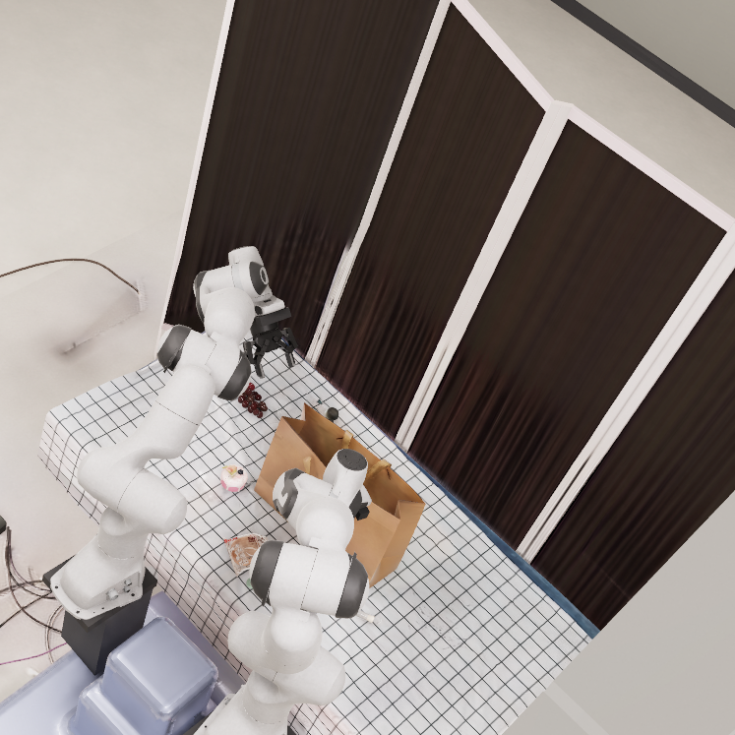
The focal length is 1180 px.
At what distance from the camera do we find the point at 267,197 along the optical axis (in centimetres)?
352.0

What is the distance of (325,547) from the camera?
216.3 cm

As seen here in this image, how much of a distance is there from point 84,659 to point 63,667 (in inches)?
2.12

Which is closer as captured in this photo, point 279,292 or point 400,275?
point 400,275

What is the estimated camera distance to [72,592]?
2696mm

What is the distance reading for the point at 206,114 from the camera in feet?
11.09

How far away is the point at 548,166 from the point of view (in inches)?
111.55

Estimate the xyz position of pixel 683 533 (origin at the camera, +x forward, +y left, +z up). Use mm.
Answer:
(3068, -817, -430)

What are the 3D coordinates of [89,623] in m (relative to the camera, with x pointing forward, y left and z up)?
(2.694, 0.634, -0.582)

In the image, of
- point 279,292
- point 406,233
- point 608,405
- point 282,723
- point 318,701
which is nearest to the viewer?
point 318,701

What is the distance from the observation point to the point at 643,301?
2.83m

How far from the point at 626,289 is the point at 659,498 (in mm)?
590

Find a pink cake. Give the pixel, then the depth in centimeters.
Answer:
(235, 473), 305.2 centimeters

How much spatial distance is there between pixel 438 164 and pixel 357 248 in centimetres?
51.2

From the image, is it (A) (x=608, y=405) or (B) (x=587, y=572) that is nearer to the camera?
(A) (x=608, y=405)

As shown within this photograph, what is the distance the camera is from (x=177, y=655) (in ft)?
8.88

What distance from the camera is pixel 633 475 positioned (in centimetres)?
311.7

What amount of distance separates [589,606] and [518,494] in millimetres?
386
